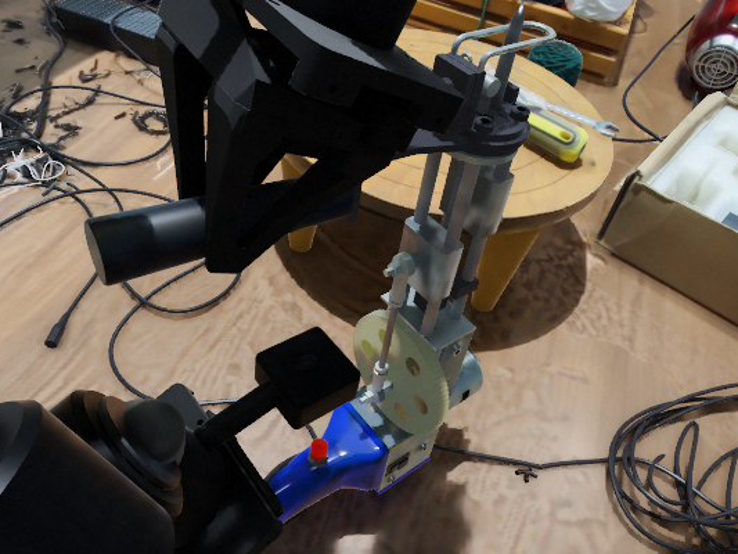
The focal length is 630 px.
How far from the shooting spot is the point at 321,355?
1.085 feet

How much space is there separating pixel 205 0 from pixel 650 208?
585mm

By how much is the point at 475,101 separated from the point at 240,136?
120 mm

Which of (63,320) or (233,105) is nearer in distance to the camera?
(233,105)

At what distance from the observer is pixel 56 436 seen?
155 millimetres

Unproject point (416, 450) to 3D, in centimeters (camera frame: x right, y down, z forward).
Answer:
(3.4, 12.4, 44.5)

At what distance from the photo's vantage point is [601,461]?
20.49 inches

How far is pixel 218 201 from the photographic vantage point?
208mm

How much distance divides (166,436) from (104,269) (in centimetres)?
6.2

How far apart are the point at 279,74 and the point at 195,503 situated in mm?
201

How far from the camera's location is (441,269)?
0.323m

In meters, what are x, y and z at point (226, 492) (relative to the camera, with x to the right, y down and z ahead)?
(-0.071, 0.107, 0.312)

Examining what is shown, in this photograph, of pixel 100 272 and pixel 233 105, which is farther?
pixel 100 272

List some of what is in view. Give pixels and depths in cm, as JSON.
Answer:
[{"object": "coiled black cable", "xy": [695, 521], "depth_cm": 46.3}]

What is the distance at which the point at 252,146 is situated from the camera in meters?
0.188

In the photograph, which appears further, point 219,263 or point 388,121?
point 219,263

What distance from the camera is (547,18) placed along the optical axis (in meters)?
1.011

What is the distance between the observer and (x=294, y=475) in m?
0.402
